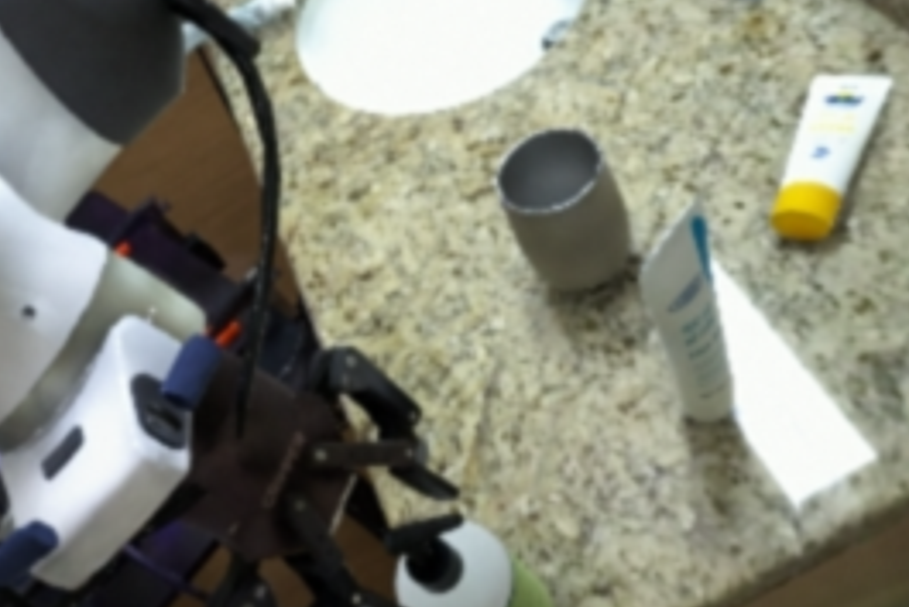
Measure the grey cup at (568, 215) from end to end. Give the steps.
Real size: about 12.4 cm
Edge pixels: (529, 137), (603, 284)
Size in the image = sqrt((603 - 529)^2 + (284 - 137)^2) = 165 px
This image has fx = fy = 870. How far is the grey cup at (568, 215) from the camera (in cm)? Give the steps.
Distance = focal length * real size / size in the image = 870 * 12.4 / 165 = 65.4 cm
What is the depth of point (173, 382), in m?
0.275
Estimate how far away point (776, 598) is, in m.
0.698
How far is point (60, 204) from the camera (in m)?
0.370
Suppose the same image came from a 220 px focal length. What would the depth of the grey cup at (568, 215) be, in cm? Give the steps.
Distance = focal length * real size / size in the image = 220 * 12.4 / 165 = 16.5 cm
